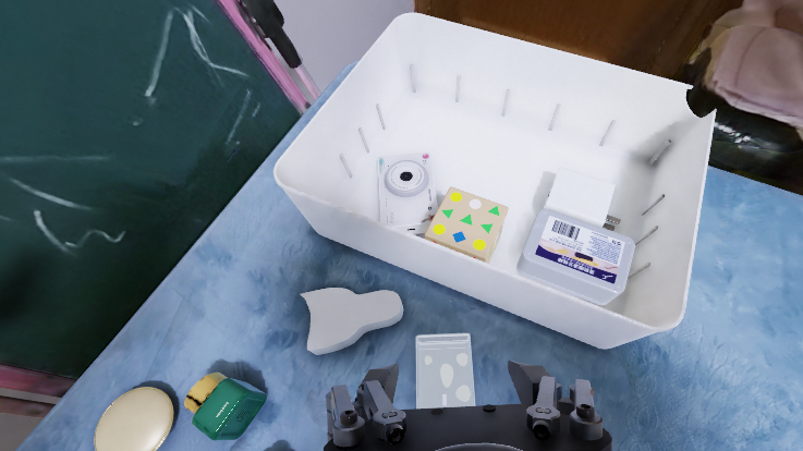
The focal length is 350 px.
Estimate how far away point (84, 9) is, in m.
0.363
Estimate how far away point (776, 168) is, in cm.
78.4
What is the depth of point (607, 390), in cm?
29.5
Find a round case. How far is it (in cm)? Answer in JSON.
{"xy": [116, 439], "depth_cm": 26.3}
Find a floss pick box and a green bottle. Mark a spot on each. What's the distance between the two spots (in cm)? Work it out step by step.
Floss pick box: at (556, 259), depth ≈ 30.7 cm
Green bottle: at (234, 415), depth ≈ 26.0 cm
Difference in the image plane ≈ 27.9 cm
Depth difference = 30.7 − 26.0 = 4.7 cm
Straight-line distance = √(difference in the image plane² + depth difference²) = √(27.9² + 4.7²) = 28.3 cm
